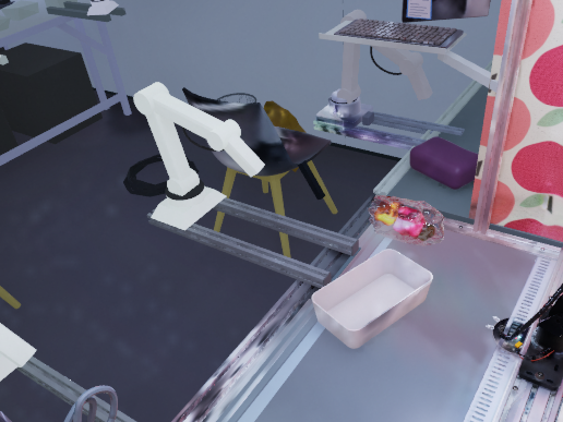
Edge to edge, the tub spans 0.14 metres.
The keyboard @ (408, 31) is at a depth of 1.32 metres.
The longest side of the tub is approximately 0.24 metres.
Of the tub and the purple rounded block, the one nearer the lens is the tub.
